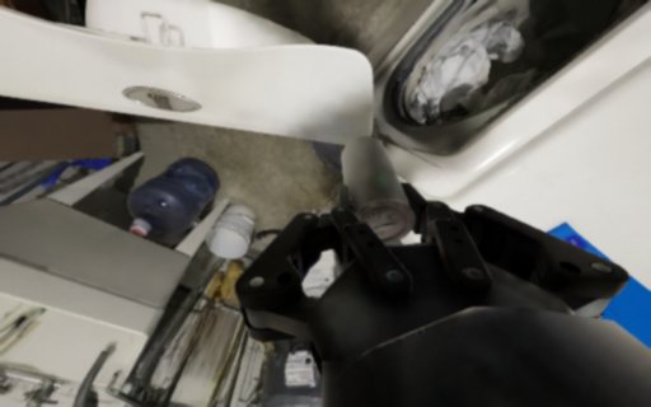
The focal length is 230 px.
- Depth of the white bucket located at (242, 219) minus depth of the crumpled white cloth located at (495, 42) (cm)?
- Roughly 73.9 centimetres farther from the camera.
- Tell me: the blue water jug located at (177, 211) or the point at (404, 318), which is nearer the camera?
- Closer: the point at (404, 318)
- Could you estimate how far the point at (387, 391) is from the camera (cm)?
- Close to 3.8 centimetres.
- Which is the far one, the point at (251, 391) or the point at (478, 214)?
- The point at (251, 391) is further away.
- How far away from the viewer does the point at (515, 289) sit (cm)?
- Looks like 7.5 centimetres.
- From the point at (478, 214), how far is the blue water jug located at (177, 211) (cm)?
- ~113.9 centimetres
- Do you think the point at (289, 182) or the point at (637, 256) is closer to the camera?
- The point at (637, 256) is closer.
